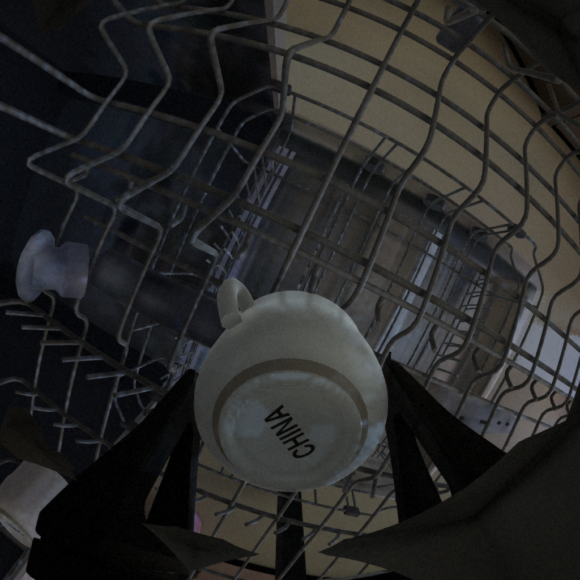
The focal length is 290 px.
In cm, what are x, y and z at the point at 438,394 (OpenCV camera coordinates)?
(13.5, 9.5, 22.7)

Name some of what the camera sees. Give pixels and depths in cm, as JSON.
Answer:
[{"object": "white cup", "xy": [282, 401], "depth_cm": 7.5}, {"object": "dish rack", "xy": [373, 165], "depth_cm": 39.0}]

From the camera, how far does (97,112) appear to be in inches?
4.98

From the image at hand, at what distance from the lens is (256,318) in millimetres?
89

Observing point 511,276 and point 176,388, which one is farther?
point 511,276

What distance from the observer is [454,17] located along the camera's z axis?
0.061 m

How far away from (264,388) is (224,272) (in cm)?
36.3

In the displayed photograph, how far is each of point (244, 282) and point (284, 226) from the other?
33.6 cm

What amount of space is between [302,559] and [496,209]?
28.44 inches

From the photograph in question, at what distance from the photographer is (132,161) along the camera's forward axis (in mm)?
134

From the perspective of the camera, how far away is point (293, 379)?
72 mm

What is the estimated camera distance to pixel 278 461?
7.6cm

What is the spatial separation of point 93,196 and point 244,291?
98 mm

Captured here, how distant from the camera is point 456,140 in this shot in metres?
0.131

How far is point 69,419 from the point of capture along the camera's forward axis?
16.2 centimetres

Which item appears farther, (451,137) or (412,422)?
(451,137)

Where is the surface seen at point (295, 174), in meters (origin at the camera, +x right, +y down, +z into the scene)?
(0.009, -0.188, 0.447)

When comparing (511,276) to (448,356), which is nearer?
(448,356)
